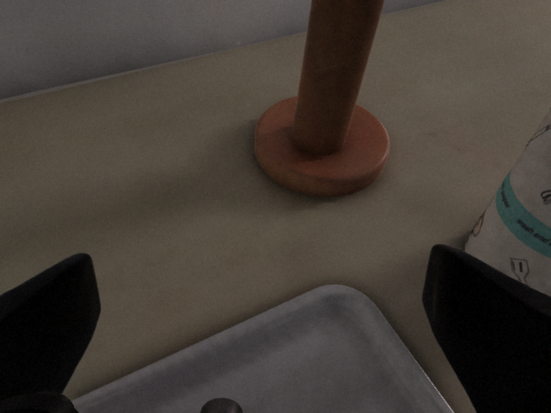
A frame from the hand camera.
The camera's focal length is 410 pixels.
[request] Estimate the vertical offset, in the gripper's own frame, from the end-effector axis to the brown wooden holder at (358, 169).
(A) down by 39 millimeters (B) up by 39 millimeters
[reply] A
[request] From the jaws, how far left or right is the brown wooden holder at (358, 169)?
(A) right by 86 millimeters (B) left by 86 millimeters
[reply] A
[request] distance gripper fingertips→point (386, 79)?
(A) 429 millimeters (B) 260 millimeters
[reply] A
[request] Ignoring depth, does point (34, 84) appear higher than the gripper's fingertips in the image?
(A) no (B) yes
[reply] B
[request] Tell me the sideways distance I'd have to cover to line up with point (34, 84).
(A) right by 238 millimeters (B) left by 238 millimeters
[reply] B
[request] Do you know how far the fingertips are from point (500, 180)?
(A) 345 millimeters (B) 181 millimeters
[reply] A
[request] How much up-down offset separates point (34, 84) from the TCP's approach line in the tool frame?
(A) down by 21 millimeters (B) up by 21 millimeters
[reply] B
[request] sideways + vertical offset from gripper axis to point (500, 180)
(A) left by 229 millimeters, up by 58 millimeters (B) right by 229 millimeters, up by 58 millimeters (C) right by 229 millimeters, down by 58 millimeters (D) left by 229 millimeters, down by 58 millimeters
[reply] C
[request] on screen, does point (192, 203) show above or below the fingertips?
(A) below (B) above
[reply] B
